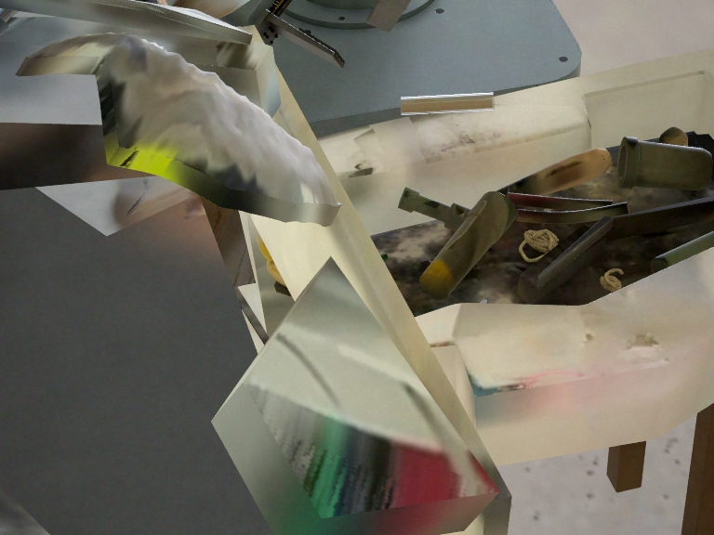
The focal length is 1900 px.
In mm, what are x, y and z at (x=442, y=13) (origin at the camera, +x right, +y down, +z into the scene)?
(117, -347, 2599)

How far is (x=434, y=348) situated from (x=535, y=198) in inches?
12.01

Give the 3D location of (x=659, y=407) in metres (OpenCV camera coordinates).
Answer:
(0.283, 0.131, 1.777)

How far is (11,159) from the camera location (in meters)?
1.420

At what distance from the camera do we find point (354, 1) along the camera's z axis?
8.476 feet

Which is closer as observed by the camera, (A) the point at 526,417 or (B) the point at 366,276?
(B) the point at 366,276

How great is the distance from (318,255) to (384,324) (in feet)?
0.468

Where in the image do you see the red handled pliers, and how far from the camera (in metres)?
[594, 206], 2.010 metres

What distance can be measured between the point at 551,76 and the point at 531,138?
0.478 metres

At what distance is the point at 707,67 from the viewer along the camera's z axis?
2.112 m

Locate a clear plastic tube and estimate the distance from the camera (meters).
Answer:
(457,104), 2.043 meters

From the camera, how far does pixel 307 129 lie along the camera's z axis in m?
1.319

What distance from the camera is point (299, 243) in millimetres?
1354

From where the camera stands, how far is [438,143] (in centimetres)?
201.3

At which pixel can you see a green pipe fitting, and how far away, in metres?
(639, 165), 2.012 metres

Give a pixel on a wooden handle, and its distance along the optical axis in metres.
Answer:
(600, 158), 2.040 metres

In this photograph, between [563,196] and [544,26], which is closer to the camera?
[563,196]

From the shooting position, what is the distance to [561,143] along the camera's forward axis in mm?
2032

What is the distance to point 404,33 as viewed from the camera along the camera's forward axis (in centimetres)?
256.2

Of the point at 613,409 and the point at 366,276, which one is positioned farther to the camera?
the point at 613,409

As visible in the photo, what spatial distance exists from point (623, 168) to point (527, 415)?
0.413 metres
